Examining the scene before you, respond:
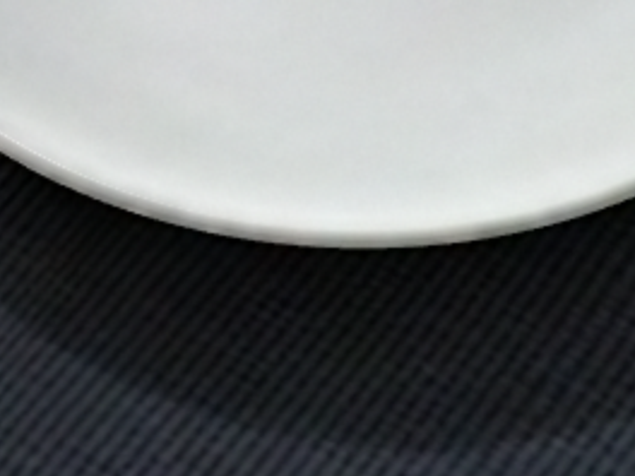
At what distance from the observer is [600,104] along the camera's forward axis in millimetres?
508

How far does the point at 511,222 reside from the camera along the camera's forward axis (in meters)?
0.48

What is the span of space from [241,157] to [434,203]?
0.04 metres

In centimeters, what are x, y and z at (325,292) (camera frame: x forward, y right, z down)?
(49.7, 0.1, 0.9)

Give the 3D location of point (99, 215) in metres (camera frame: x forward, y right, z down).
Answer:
(0.505, -0.037, -0.004)

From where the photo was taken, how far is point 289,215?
47.9cm

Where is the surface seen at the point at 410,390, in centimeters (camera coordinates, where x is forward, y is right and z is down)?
(48.6, 1.5, 2.5)

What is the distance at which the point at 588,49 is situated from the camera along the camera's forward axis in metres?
0.52

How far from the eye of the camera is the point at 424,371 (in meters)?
0.49

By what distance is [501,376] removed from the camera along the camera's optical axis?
19.24 inches

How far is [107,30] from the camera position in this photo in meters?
0.52

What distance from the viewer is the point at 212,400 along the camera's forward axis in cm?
48.4

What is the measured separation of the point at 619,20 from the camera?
525 millimetres
